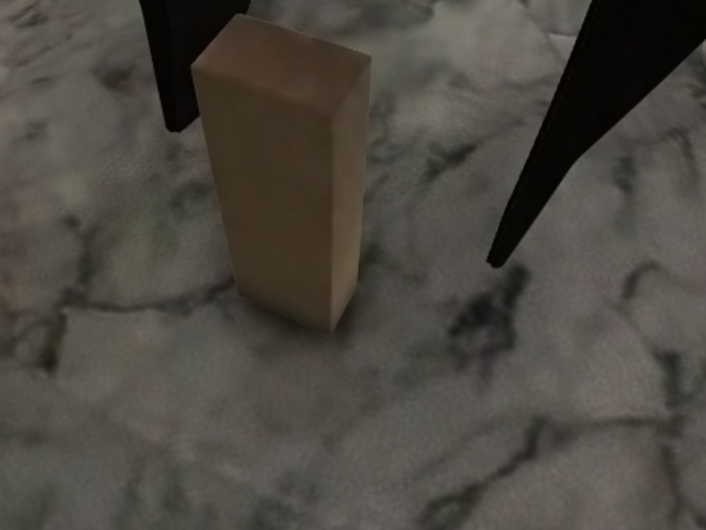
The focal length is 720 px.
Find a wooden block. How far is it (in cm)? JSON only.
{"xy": [278, 76], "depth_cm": 10.8}
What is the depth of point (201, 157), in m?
0.197
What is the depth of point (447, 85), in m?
0.210
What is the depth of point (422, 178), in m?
0.190
